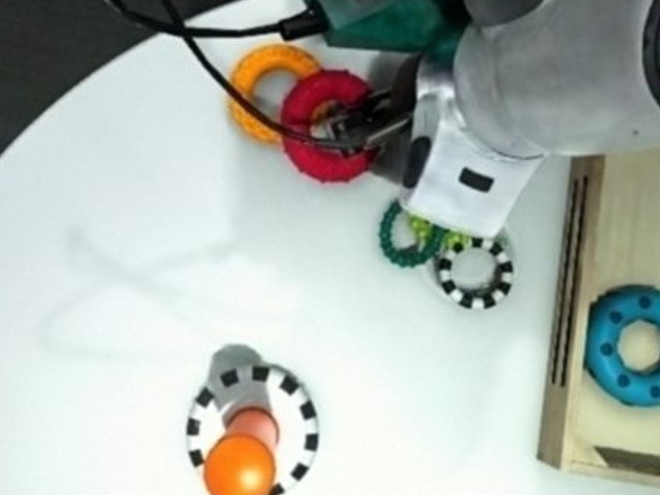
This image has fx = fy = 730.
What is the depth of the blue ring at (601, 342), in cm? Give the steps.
Physical size: about 9.6 cm
Opposite edges: (643, 288), (643, 406)
Apparent size = 406 - 288 = 118 px
Depth = focal length * physical size / apparent size = 730 * 9.6 / 118 = 59.4 cm
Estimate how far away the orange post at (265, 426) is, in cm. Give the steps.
Physical size: about 10.5 cm
Opposite edges: (193, 463), (313, 403)
Apparent size = sqrt((313 - 193)^2 + (463 - 403)^2) = 134 px
Depth = focal length * physical size / apparent size = 730 * 10.5 / 134 = 57.2 cm
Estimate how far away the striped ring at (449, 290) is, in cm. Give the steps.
Physical size: about 5.9 cm
Opposite edges: (439, 273), (512, 273)
Apparent size = 512 - 439 = 73 px
Depth = focal length * physical size / apparent size = 730 * 5.9 / 73 = 59.0 cm
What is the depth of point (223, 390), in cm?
57.5
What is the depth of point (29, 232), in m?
0.615
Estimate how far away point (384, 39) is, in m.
0.427
